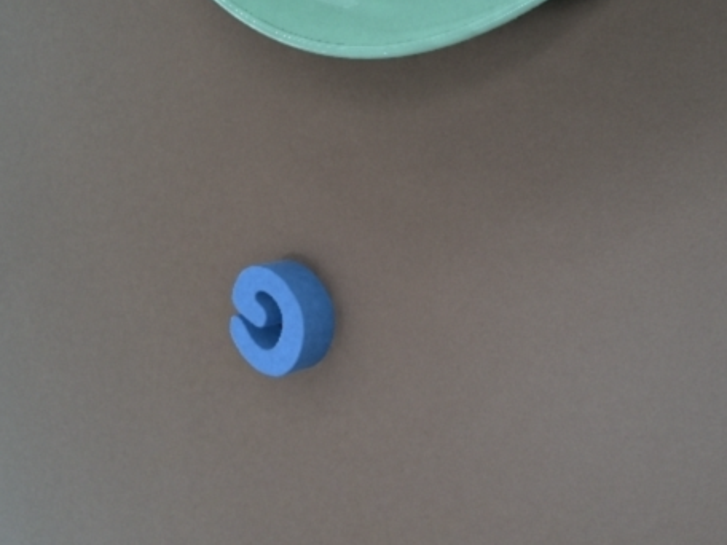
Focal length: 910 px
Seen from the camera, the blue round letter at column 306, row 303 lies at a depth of 0.25 m.
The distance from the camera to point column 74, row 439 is 0.37 m.
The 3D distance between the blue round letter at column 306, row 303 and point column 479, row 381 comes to 0.05 m.
